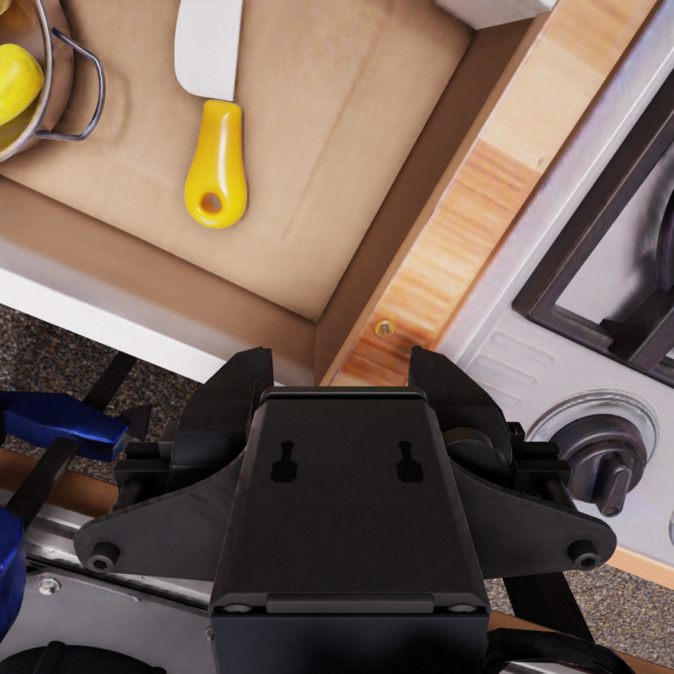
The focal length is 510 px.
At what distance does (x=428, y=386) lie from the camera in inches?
4.93

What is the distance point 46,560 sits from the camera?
208 mm

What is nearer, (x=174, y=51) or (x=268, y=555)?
(x=268, y=555)

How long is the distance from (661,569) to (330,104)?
259 mm

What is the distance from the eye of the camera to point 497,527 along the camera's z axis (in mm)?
94

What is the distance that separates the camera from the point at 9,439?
85.9 cm

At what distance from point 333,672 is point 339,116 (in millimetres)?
213

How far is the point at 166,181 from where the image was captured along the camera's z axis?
0.775ft

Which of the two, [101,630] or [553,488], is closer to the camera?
[553,488]

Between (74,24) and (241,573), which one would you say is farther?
(74,24)

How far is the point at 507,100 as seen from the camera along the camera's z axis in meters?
0.14

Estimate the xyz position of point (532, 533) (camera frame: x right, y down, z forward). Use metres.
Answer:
(0.036, 0.036, 0.095)

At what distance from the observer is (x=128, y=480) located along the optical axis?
110mm

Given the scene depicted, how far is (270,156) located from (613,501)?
191 millimetres

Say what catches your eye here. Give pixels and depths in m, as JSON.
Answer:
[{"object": "knife", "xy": [208, 173], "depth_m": 0.219}]

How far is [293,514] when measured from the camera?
59mm

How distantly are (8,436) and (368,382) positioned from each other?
0.88 m

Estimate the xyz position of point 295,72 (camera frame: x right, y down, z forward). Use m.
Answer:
(-0.017, -0.111, 0.216)
